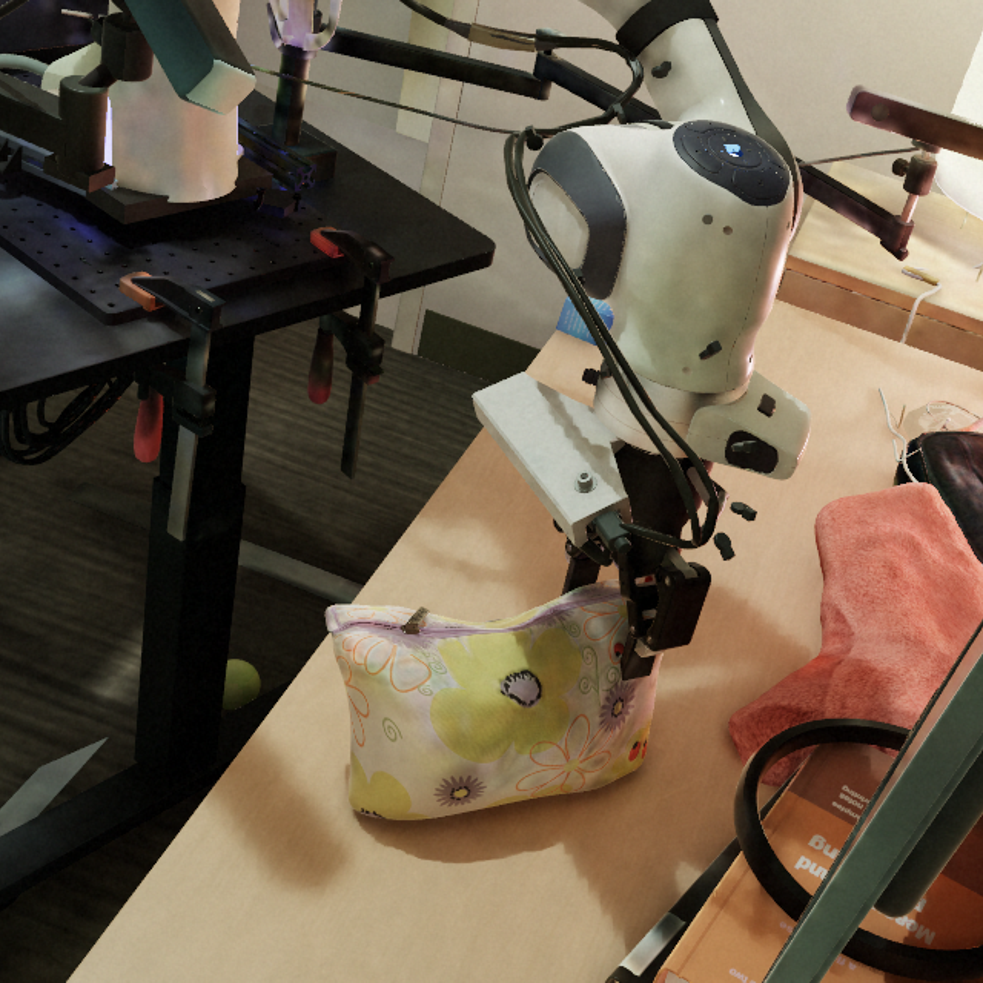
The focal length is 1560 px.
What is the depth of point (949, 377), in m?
1.705
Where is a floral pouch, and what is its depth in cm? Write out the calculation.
Location: (512, 681)
Edges: (492, 620), (510, 803)
Apparent size = sqrt((510 - 492)^2 + (803 - 620)^2) = 184 px
Real size: about 11.7 cm
Distance from the camera = focal length * real size / apparent size = 1560 * 11.7 / 184 = 99.2 cm
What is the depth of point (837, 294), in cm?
199.9
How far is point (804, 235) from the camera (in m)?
2.050
